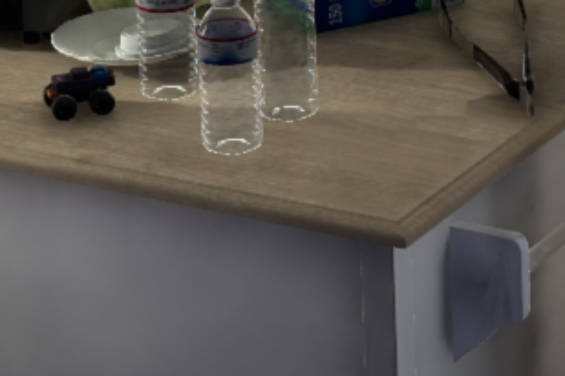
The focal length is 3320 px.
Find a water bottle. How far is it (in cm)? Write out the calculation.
Position in the image: (234, 132)
Endpoints: (224, 5), (234, 154)
Size in pixels = sqrt((234 - 224)**2 + (154 - 5)**2) = 149 px
Physical size ~ 15.6 cm
Depth = focal length * physical size / size in pixels = 3320 * 15.6 / 149 = 347.6 cm
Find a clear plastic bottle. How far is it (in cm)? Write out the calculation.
Position in the image: (172, 33)
Endpoints: (137, 13), (195, 11)
Size in pixels = sqrt((195 - 137)**2 + (13 - 11)**2) = 58 px
Physical size ~ 6.2 cm
Depth = focal length * physical size / size in pixels = 3320 * 6.2 / 58 = 354.9 cm
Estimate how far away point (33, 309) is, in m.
3.553
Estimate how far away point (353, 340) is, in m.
3.319
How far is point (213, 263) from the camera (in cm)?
339.0
